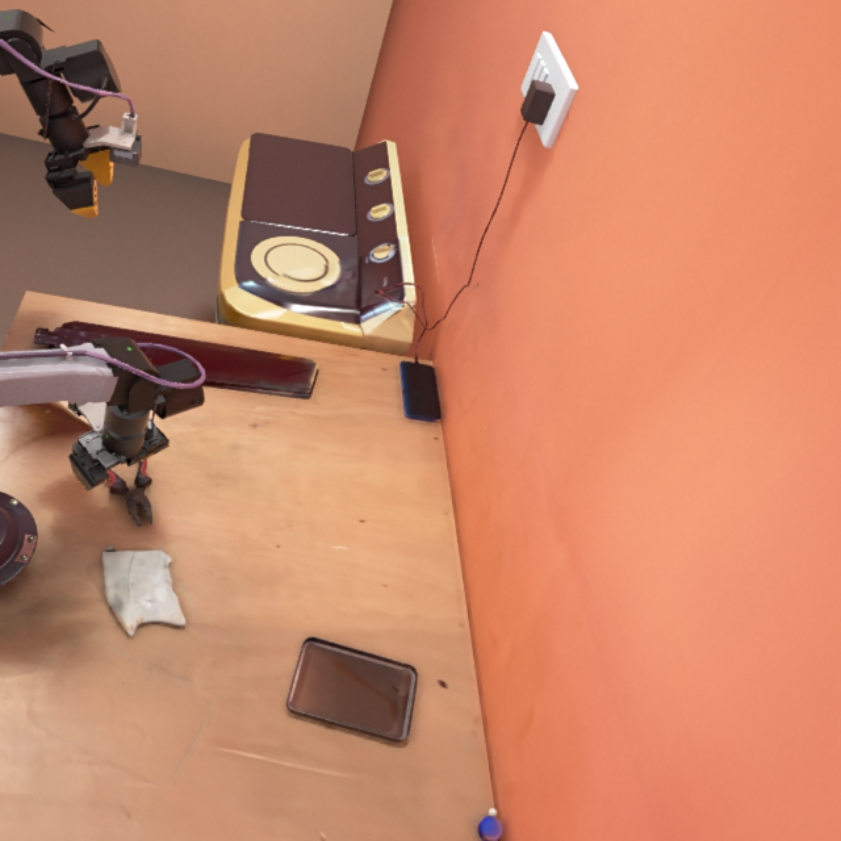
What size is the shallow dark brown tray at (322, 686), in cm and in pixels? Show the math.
Actual span ~ 17.8 cm
Edge pixels: (294, 672), (413, 706)
Apparent span = sqrt((413 - 294)**2 + (706 - 672)**2) = 124 px
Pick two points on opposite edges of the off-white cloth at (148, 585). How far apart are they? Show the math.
Actual span ~ 9.2 cm
Edge pixels: (105, 593), (172, 581)
Apparent span = sqrt((172 - 105)**2 + (593 - 581)**2) = 68 px
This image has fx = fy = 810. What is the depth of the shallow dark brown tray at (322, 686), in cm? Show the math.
Distance from the camera = focal length * actual span / apparent span = 810 * 17.8 / 124 = 116.3 cm
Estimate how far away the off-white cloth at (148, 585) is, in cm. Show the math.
Distance from the camera = focal length * actual span / apparent span = 810 * 9.2 / 68 = 109.6 cm
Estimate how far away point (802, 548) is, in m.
0.640
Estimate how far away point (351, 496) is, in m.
1.407
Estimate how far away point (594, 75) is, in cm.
115.7
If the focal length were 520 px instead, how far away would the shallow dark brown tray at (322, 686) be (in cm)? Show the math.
Distance from the camera = focal length * actual span / apparent span = 520 * 17.8 / 124 = 74.6 cm
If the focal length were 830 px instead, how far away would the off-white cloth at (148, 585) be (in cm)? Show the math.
Distance from the camera = focal length * actual span / apparent span = 830 * 9.2 / 68 = 112.3 cm
